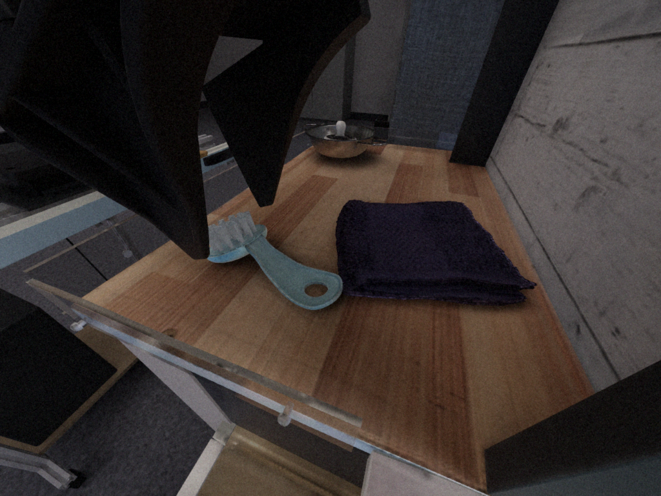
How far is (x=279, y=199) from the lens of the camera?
22.5cm

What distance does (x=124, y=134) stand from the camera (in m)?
0.080

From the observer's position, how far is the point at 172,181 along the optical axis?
0.078 meters

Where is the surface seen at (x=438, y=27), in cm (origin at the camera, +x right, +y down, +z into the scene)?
(14.3, -29.2, 30.5)

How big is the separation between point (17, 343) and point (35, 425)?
191 millimetres

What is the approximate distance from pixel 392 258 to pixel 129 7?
13.8 cm

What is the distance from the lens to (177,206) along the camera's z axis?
0.097m

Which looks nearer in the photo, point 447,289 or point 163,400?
point 447,289

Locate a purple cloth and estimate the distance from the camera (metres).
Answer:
[443, 254], 0.149 metres

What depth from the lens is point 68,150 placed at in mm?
86

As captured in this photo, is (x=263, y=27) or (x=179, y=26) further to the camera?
(x=263, y=27)

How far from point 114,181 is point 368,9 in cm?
13.3

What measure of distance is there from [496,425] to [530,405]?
0.061 ft

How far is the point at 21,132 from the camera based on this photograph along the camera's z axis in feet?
0.252

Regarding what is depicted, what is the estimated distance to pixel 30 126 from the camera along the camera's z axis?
0.258 ft

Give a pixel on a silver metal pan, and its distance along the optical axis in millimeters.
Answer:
(353,146), 295 millimeters

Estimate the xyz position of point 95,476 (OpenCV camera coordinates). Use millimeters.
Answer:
(-504, 492, 495)

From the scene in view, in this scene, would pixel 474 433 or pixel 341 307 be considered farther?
pixel 341 307

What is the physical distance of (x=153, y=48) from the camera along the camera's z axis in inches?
1.76
